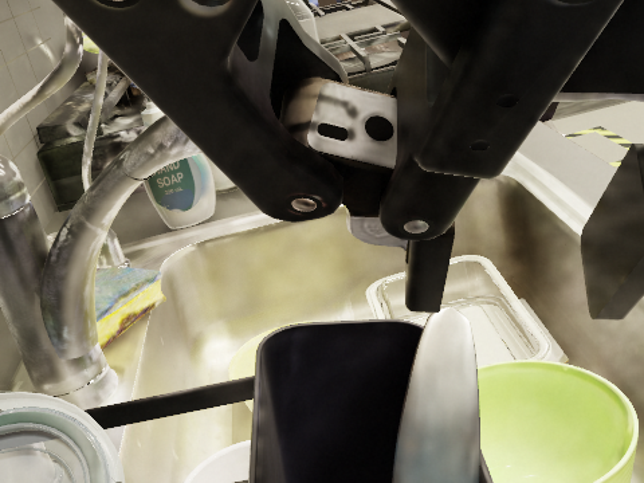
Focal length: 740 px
> Left or right of the gripper: the tap handle at (71, 40)?
Left
> find the forward offset of the tap spout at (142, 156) from the fingertips along the gripper's axis
18.6 cm
> Figure out the distance from the fingertips to the spot at (20, 412).
15.4 cm
> In which direction and by how much should the end effector translate sideways to align with the tap spout?
Left 15.2 cm
> What forward distance along the gripper's pointing direction separates the fingertips from the tap handle at (71, 40)?
18.0 cm
> Going by the picture from the wrist, should the gripper shift up or shift down to point at the tap spout?
Up
